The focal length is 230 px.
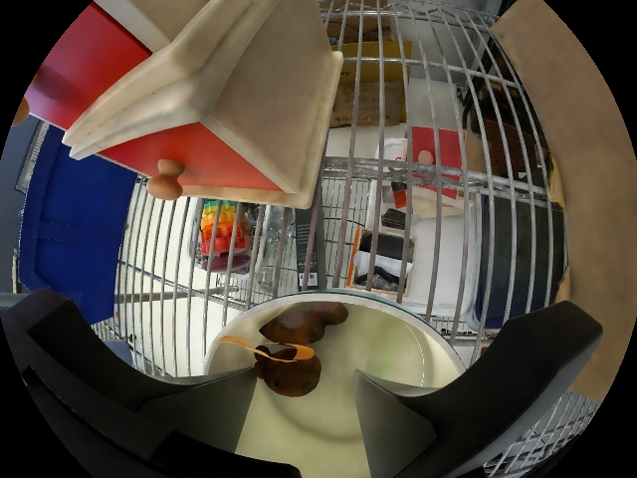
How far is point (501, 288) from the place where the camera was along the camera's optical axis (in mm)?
396

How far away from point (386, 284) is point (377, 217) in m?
0.358

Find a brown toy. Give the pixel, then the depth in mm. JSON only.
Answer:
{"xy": [284, 378], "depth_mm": 108}

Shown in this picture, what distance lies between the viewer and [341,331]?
129mm

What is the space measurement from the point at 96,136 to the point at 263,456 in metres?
0.190

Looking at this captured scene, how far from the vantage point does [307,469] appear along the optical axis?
86mm

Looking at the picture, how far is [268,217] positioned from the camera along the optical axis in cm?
65.3

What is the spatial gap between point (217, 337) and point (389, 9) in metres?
1.071

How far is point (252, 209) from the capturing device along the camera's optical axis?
2.280 ft

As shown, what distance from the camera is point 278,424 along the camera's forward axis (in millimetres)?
117

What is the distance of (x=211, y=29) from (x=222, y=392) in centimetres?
12.2

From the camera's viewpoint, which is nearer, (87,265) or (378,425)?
(378,425)

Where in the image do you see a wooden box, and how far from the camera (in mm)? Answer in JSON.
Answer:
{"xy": [242, 124], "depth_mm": 73}

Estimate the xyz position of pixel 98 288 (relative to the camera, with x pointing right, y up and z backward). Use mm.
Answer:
(-254, -57, -167)

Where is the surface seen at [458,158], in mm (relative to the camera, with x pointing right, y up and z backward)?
(198, 113, -264)

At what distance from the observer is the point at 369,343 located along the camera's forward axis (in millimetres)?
125

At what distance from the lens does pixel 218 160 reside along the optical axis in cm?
10.0

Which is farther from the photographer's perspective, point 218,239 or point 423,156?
point 218,239

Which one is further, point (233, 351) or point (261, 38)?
point (233, 351)
